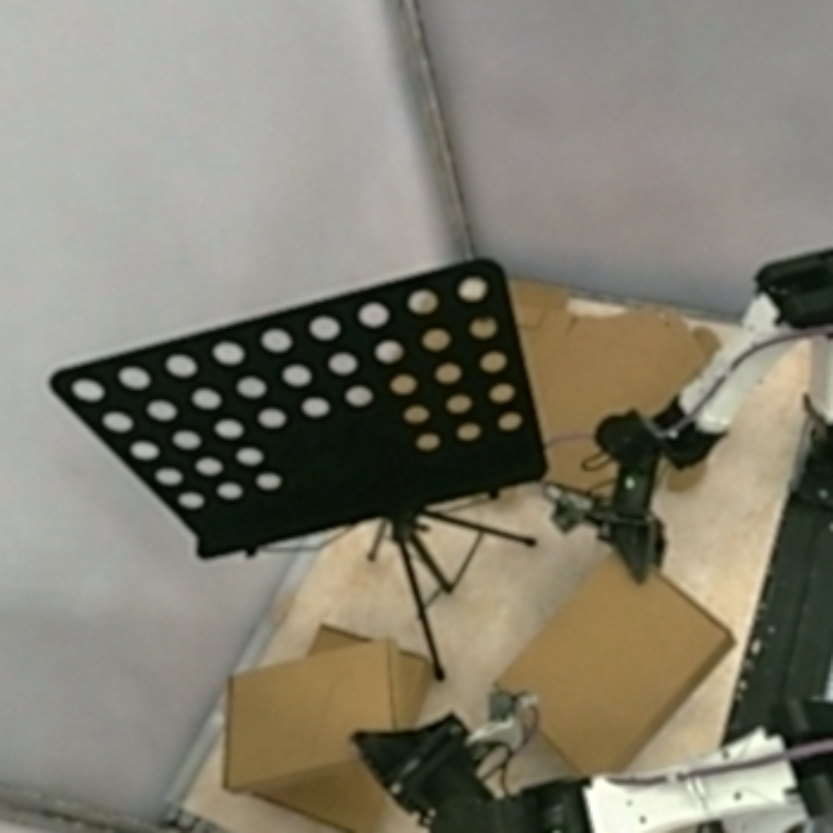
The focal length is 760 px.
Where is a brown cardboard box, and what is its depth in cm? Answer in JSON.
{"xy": [622, 700], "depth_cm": 95.5}
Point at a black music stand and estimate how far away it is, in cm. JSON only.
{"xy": [332, 462], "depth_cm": 78.0}
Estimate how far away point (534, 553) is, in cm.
124.7
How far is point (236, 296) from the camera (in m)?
1.019
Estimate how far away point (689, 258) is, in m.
1.401
